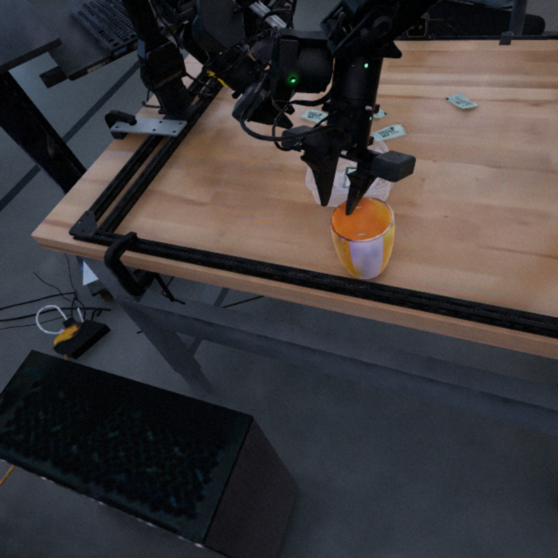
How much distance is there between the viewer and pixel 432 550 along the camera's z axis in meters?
1.192

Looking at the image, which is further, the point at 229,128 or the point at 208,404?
the point at 229,128

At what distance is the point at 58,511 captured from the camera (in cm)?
144.5

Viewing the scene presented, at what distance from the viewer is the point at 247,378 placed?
1591 millimetres

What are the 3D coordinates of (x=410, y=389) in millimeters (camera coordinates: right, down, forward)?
(266, 224, 947)

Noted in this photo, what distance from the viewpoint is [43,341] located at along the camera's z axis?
73.79 inches

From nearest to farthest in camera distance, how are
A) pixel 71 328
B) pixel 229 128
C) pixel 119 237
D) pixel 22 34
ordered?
pixel 119 237 < pixel 229 128 < pixel 22 34 < pixel 71 328

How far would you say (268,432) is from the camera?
1.462 meters

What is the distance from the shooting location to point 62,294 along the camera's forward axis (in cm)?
200.2

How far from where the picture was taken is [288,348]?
1013 mm

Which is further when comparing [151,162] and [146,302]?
[146,302]

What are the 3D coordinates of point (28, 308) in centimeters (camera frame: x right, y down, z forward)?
(-107.6, 12.5, 200.3)

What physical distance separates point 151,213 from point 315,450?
0.886 metres

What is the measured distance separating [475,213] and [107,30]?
1162mm

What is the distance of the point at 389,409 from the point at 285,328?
0.610m

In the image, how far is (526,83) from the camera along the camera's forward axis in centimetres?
91.9

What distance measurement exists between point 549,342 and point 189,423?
0.653 metres
